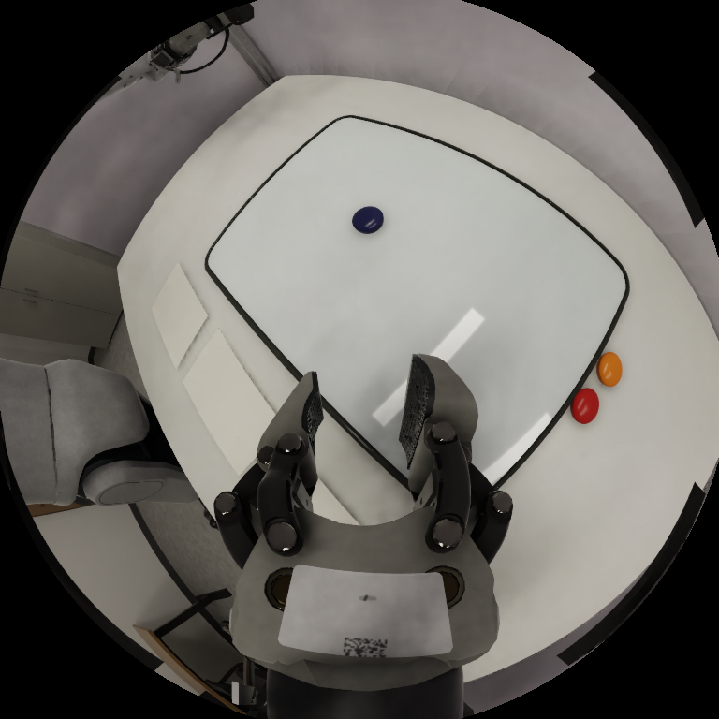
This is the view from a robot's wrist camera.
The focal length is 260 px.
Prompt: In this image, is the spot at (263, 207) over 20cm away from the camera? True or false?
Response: True.

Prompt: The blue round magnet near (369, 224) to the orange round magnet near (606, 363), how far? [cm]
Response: About 24.3cm.

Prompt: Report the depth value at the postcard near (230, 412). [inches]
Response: About 9.8in.

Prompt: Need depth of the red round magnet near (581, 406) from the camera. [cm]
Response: About 14.9cm.

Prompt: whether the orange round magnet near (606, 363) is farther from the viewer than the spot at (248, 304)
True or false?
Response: False.

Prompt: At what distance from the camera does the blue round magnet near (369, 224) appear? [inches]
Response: About 8.3in.

